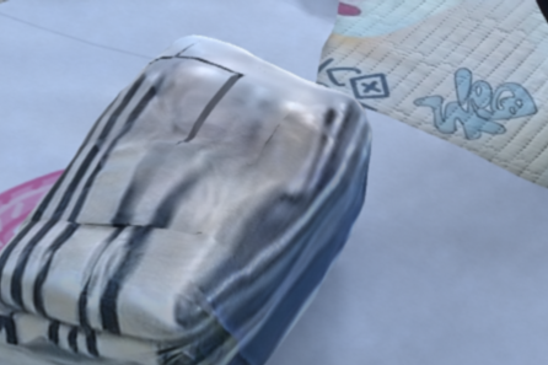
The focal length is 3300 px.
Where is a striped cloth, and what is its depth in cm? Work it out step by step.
Location: (218, 213)
Edges: (67, 166), (290, 330)
Size in the image = sqrt((290 - 67)^2 + (330 - 166)^2) = 277 px
Physical size: about 17.2 cm
Depth = focal length * physical size / size in the image = 3300 * 17.2 / 277 = 204.9 cm
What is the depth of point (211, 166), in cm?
201.1
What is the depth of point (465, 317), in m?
2.142
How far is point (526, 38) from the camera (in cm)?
238.7
